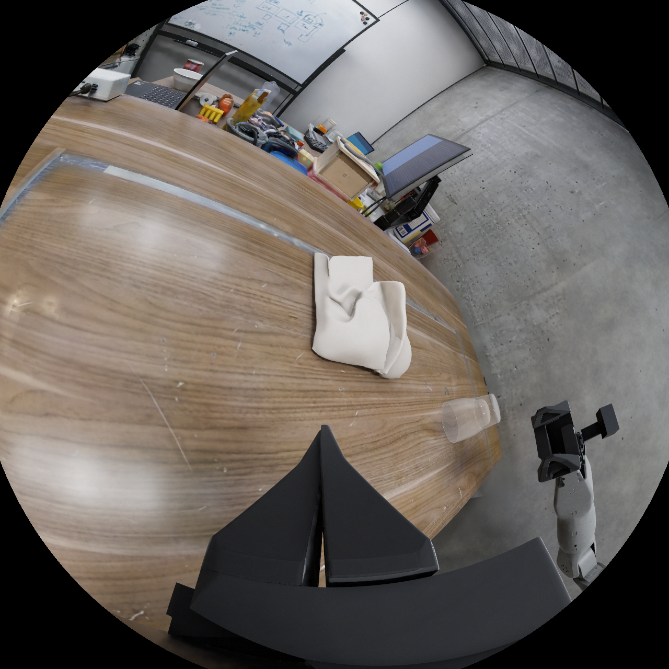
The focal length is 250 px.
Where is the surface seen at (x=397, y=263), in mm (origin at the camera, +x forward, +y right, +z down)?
(626, 169, -191)

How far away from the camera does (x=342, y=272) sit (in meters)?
0.32

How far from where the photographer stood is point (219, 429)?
0.17m

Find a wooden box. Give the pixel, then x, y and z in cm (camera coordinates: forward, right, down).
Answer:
(337, 158), at (53.3, 0.8, -46.1)

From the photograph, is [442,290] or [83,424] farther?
[442,290]

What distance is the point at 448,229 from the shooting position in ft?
3.69

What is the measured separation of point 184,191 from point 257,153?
0.25 meters

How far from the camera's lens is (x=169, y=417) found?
0.470ft

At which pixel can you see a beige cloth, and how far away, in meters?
(346, 293), 0.291 meters

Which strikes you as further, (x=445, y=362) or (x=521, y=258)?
(x=521, y=258)

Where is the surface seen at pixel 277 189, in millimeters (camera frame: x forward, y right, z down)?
(373, -99, -253)

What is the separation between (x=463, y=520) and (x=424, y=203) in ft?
4.39

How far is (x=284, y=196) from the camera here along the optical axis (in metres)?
0.38

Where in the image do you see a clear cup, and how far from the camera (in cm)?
(472, 413), 40.1 cm

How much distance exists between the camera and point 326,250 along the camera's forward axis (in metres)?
0.39

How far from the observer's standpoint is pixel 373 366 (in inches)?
12.16

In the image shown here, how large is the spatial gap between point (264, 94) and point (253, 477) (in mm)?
777

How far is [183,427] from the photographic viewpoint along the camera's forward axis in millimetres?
148

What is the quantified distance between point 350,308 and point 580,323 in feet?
3.12

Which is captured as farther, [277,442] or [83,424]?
[277,442]
